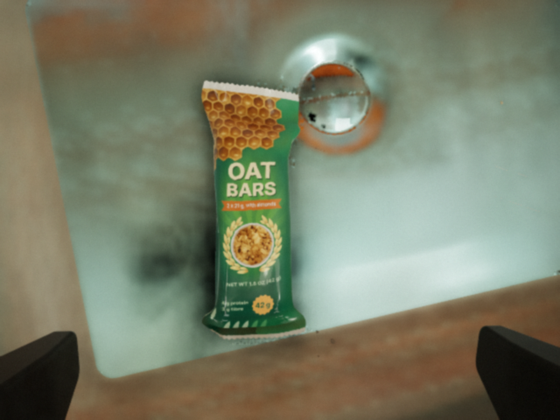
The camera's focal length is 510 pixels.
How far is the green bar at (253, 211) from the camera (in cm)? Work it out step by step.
Actual span: about 13.7 cm
Edge pixels: (253, 85), (254, 337)
Span in the image = sqrt((254 - 253)^2 + (337 - 85)^2) = 252 px
Distance from the camera = focal length * actual span / span in the image = 510 * 13.7 / 252 = 27.7 cm
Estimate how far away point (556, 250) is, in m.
0.315
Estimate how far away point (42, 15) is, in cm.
27.8
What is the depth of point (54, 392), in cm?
9.2
